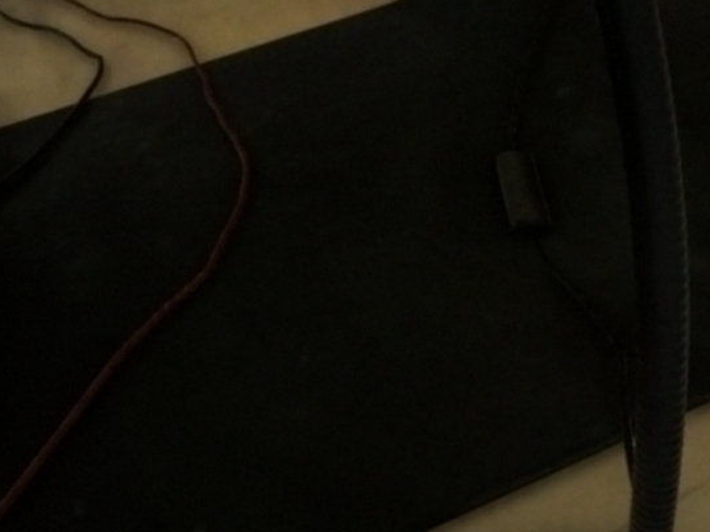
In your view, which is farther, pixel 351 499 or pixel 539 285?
pixel 539 285

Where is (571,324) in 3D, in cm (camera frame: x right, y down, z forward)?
(9.5, 2.6, 36.1)

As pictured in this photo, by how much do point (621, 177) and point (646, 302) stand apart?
324mm

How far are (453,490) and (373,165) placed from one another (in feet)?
0.702

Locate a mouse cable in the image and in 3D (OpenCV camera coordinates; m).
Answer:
(156,319), at (-0.096, 0.026, 0.397)

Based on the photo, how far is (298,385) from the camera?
0.358 m

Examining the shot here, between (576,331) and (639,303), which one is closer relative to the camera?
(639,303)

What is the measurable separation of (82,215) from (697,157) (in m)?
0.337

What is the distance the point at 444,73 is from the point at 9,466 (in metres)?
0.345

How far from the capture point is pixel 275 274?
413 mm

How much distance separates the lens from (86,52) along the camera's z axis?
2.065ft

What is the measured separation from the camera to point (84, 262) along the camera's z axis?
1.450 feet

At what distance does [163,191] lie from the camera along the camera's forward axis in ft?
1.574

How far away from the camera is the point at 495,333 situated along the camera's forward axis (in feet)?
1.192

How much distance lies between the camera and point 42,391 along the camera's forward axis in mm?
377

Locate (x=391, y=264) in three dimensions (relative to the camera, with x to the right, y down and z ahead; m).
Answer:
(0.018, -0.001, 0.406)

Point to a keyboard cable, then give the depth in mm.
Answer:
(62, 128), 542 mm

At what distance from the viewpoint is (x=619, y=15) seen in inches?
3.81

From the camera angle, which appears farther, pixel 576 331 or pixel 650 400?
pixel 576 331
